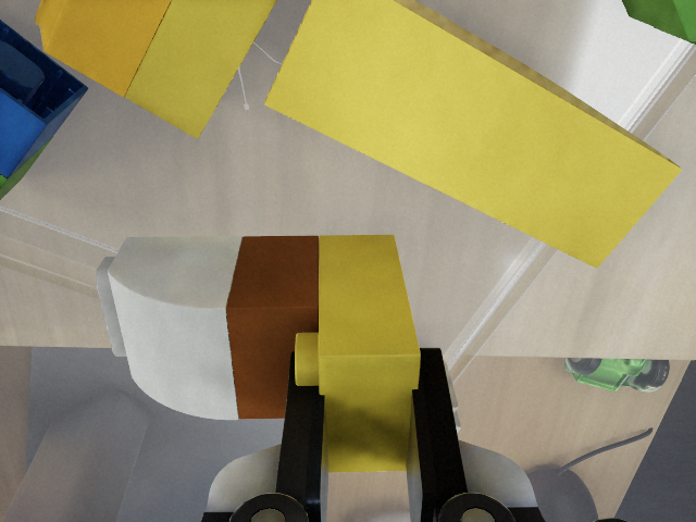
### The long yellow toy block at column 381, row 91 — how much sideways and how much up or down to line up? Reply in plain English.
Needs 0.3 centimeters right and 5.5 centimeters up to point at the long yellow toy block at column 381, row 91.

